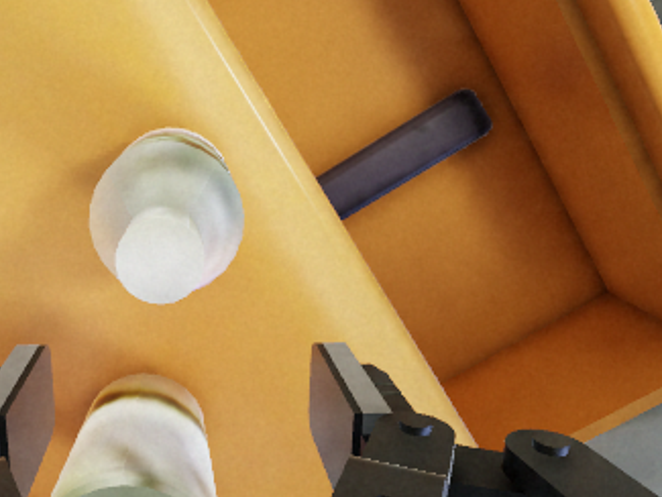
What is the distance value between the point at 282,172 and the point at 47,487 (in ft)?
0.716

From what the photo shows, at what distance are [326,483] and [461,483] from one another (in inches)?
11.62

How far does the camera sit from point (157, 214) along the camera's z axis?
0.613 ft

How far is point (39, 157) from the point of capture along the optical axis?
0.311 meters

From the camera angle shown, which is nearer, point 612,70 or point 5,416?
point 5,416

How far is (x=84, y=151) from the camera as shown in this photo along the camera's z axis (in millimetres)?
316

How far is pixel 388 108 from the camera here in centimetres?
53.2

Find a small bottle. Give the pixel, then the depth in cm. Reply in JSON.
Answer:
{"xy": [176, 206], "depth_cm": 20.5}

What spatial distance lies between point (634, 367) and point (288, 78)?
30.8 centimetres

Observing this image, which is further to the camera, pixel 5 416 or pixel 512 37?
pixel 512 37

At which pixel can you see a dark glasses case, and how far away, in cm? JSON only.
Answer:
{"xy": [445, 129], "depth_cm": 52.4}

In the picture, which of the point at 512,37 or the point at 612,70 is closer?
the point at 612,70

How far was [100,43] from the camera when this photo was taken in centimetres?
30.6

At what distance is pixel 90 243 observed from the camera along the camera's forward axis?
32.6 centimetres

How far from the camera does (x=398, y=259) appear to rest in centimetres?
56.2

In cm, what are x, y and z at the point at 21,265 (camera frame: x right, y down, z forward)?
(-15.9, 0.9, 32.1)

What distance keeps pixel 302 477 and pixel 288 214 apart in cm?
15.0

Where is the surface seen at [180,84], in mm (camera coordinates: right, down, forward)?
(-74, -78, 318)

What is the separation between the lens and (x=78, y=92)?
309 millimetres
